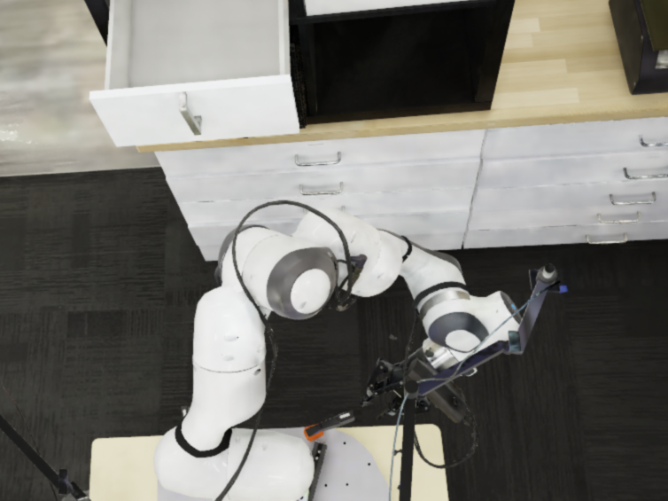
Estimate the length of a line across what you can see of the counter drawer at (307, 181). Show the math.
Real span ≈ 76.0 cm
Edge pixels: (171, 190), (478, 171)
Span in the image = √((478 − 171)² + (190 − 171)²) = 308 px
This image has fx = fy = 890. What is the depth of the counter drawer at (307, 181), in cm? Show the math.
Depth = focal length × real span ÷ span in the image = 890 × 76.0 ÷ 308 = 219.6 cm
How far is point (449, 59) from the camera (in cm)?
196.2
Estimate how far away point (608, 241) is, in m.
2.491
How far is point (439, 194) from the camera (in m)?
2.279
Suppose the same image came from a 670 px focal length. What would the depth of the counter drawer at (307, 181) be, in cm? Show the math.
Depth = focal length × real span ÷ span in the image = 670 × 76.0 ÷ 308 = 165.3 cm
